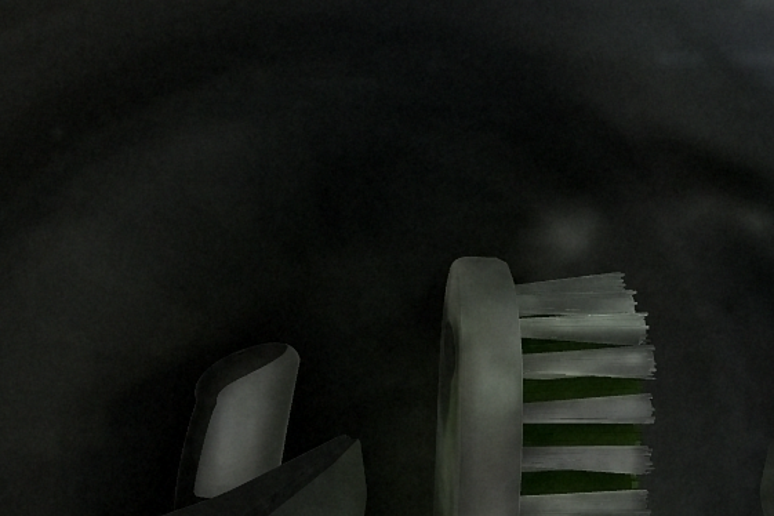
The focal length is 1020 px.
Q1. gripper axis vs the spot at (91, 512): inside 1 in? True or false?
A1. false

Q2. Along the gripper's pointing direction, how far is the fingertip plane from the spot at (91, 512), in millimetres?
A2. 9 mm

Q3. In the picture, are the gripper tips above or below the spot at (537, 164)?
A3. below

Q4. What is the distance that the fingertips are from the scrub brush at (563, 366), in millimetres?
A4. 15 mm

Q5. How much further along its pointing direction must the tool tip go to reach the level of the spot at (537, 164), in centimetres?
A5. 5.9 cm

